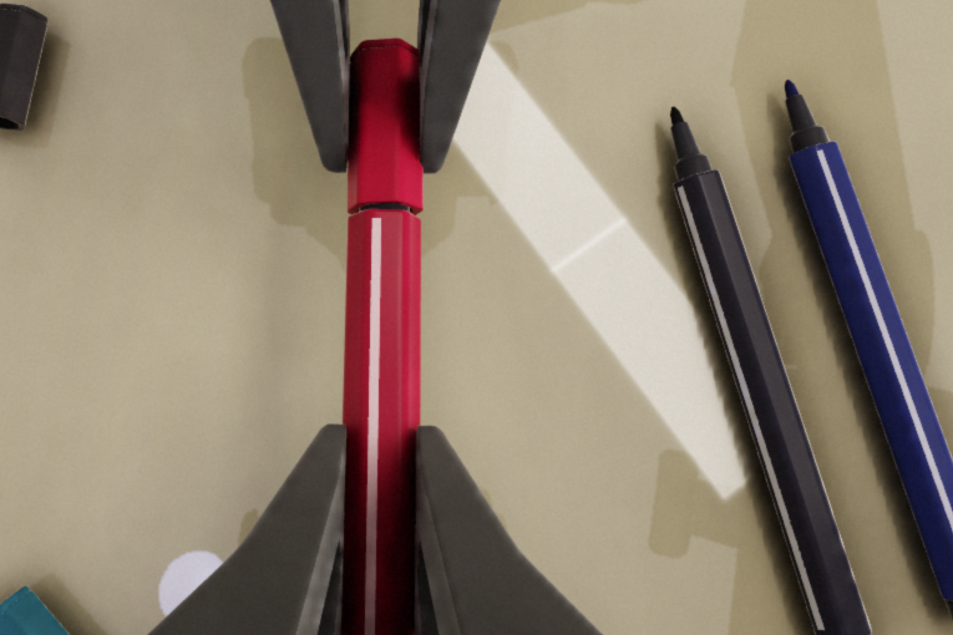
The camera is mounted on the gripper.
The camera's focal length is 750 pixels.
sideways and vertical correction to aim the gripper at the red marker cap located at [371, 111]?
The move is 0.1 cm to the left and 4.2 cm up.
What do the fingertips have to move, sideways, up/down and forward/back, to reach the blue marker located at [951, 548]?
Shift 11.3 cm to the right, 4.7 cm down and 2.3 cm forward.
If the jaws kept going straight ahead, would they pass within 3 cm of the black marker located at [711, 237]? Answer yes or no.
no
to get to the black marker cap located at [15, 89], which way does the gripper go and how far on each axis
Estimate: 8.1 cm to the left, 2.9 cm up and 8.2 cm forward.
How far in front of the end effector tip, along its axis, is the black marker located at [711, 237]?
I'd say 6.3 cm.
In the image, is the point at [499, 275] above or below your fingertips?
In the image, the point at [499, 275] is above the fingertips.
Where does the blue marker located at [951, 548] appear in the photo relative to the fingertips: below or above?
In the photo, the blue marker located at [951, 548] is below the fingertips.
